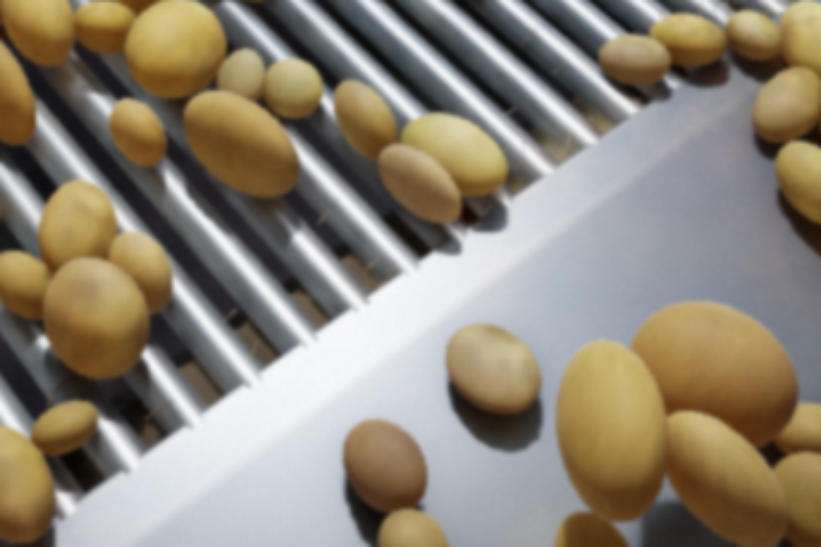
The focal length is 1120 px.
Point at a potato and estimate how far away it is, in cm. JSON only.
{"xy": [230, 151], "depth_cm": 51.5}
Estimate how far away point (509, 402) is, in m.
0.475
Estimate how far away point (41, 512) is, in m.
0.430
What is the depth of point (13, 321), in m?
0.502
